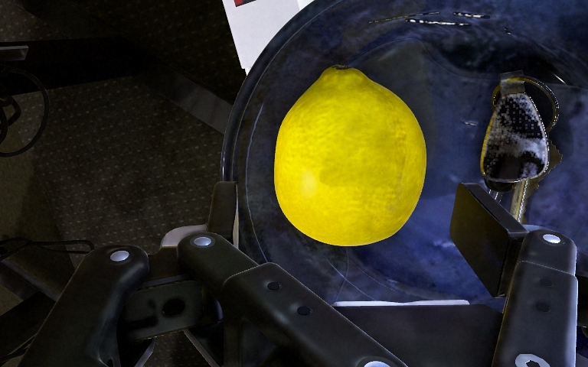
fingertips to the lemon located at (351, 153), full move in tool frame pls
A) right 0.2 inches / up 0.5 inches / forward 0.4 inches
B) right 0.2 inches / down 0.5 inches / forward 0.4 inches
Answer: A
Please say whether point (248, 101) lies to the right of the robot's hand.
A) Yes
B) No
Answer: B
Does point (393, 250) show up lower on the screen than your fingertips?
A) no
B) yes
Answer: B
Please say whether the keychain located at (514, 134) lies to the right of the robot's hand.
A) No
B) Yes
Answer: B
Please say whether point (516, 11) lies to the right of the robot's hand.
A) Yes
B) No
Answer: A
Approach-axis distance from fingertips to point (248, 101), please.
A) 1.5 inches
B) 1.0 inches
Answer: A
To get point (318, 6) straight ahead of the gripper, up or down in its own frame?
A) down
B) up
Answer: B
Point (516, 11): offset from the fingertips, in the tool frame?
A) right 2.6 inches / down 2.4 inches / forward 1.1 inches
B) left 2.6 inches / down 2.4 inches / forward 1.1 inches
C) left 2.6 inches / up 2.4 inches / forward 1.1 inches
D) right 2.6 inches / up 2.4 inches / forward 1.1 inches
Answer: D
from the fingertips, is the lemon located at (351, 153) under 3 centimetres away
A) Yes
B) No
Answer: A
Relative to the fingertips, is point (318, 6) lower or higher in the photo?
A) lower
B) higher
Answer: B
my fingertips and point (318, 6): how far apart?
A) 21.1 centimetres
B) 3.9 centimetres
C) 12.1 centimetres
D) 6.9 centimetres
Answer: D
